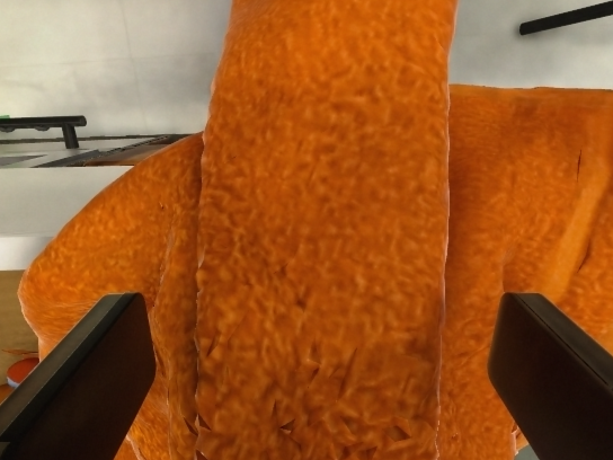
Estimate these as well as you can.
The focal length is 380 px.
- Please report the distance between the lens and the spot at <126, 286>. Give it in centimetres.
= 11
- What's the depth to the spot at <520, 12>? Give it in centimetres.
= 60
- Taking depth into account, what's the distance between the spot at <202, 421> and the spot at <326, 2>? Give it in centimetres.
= 9
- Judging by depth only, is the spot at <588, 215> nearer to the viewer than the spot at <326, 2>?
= no
